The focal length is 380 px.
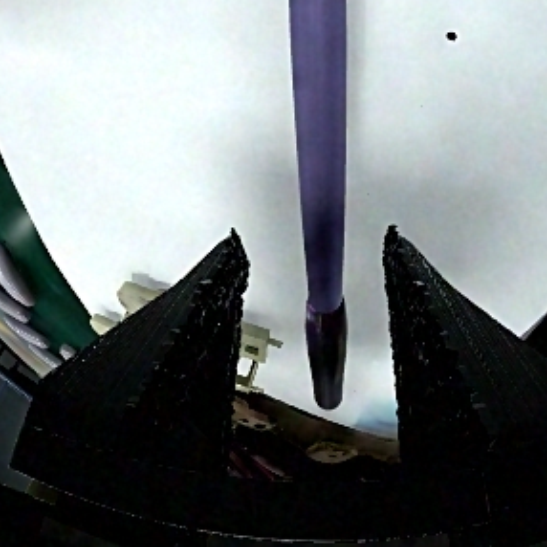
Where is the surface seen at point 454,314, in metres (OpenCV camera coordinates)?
(0.035, 0.009, 0.069)

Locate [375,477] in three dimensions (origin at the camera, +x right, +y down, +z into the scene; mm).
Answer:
(111, 253, 405)

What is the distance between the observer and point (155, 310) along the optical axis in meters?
0.08

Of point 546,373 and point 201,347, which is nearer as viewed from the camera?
point 546,373

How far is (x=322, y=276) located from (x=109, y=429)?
3.59 inches

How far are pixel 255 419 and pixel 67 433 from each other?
30.4cm

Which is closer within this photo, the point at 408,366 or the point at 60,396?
the point at 60,396

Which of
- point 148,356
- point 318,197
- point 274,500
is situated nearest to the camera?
point 274,500

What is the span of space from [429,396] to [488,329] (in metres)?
0.03

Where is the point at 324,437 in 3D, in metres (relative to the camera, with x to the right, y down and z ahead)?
(0.048, 0.179, 0.383)

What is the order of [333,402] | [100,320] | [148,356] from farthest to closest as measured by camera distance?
[100,320], [333,402], [148,356]

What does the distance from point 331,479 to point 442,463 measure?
1.318 feet

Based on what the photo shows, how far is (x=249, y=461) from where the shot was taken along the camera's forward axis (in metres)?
0.41

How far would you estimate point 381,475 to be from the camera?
39.2 centimetres

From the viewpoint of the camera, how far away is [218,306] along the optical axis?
0.313 ft

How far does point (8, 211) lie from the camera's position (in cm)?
25.6

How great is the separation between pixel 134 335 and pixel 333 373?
0.489 feet

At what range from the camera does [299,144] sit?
8.8 cm

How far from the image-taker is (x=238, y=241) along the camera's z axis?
0.354ft

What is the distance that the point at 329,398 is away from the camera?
0.24 m

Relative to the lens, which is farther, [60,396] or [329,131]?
[329,131]

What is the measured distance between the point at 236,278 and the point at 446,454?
0.07 m

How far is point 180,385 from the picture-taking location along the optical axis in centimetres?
7.0
